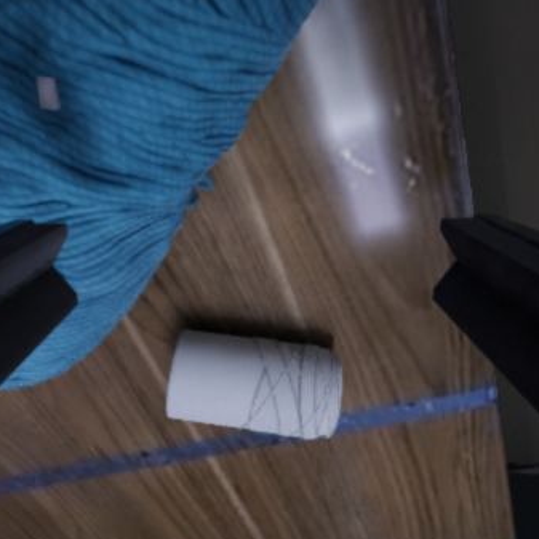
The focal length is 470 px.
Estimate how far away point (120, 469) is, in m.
0.384
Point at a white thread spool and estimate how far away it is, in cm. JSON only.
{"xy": [247, 378], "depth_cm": 26.1}
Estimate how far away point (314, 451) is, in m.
0.361
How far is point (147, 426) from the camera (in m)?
0.354
